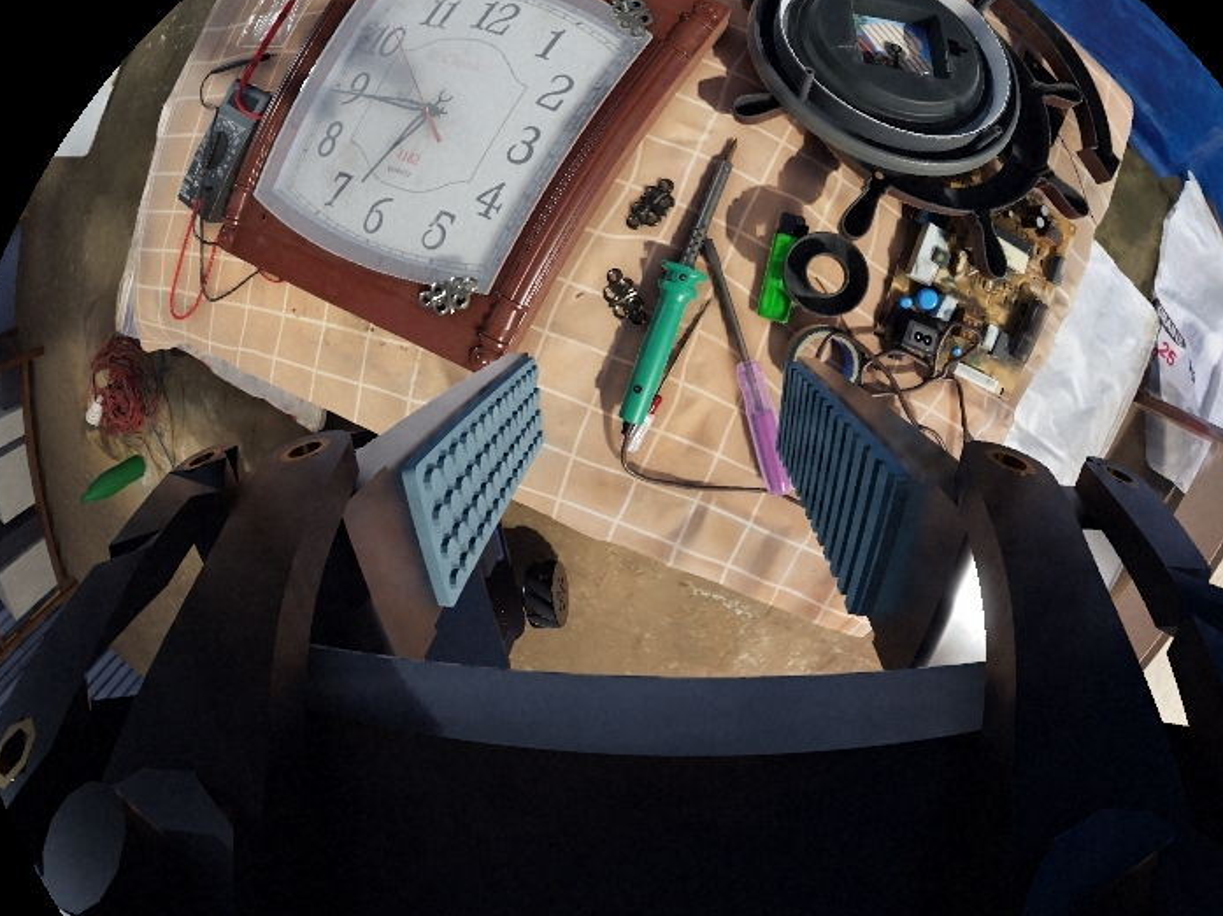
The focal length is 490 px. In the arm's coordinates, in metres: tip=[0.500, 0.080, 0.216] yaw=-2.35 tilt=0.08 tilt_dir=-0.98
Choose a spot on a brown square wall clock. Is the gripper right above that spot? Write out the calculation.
Brown square wall clock: pixel (500, 157)
Where the gripper would land: (660, 328)
Gap right in the picture ≈ -0.104 m
Gap up in the picture ≈ 0.124 m
Picture right, in the arm's axes = (cos(yaw), sin(yaw)) = (cos(-2.35), sin(-2.35)) = (-0.703, -0.711)
Picture up, in the arm's axes = (-sin(yaw), cos(yaw)) = (0.711, -0.703)
Move = gap right × picture right + gap up × picture up = -0.104 × (-0.703, -0.711) + 0.124 × (0.711, -0.703) = (0.161, -0.013) m
Goal = tip + move = (0.500, 0.080) + (0.161, -0.013) = (0.661, 0.067) m
Length of the move = √(0.161² + (-0.013)²) = 0.162 m
Lined up (within 0.02 m)? 0.162 ≥ 0.02, so no
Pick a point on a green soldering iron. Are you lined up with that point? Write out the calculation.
Green soldering iron: pixel (641, 388)
Where the gripper would land: (660, 328)
Gap right in the picture ≈ -0.013 m
Gap up in the picture ≈ -0.041 m
Picture right, in the arm's axes = (cos(yaw), sin(yaw)) = (cos(-2.35), sin(-2.35)) = (-0.703, -0.711)
Picture up, in the arm's axes = (-sin(yaw), cos(yaw)) = (0.711, -0.703)
Move = gap right × picture right + gap up × picture up = -0.013 × (-0.703, -0.711) + (-0.041) × (0.711, -0.703) = (-0.020, 0.038) m
Goal = tip + move = (0.500, 0.080) + (-0.020, 0.038) = (0.480, 0.118) m
Length of the move = √((-0.020)² + 0.038²) = 0.043 m
Lined up (within 0.02 m)? 0.043 ≥ 0.02, so no
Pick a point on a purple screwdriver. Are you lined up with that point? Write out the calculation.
Purple screwdriver: pixel (764, 422)
Where the gripper would land: (660, 328)
Gap right in the picture ≈ 0.075 m
Gap up in the picture ≈ -0.064 m
Picture right, in the arm's axes = (cos(yaw), sin(yaw)) = (cos(-2.35), sin(-2.35)) = (-0.703, -0.711)
Picture up, in the arm's axes = (-sin(yaw), cos(yaw)) = (0.711, -0.703)
Move = gap right × picture right + gap up × picture up = 0.075 × (-0.703, -0.711) + (-0.064) × (0.711, -0.703) = (-0.098, -0.008) m
Goal = tip + move = (0.500, 0.080) + (-0.098, -0.008) = (0.402, 0.072) m
Length of the move = √((-0.098)² + (-0.008)²) = 0.098 m
Lined up (within 0.02 m)? 0.098 ≥ 0.02, so no
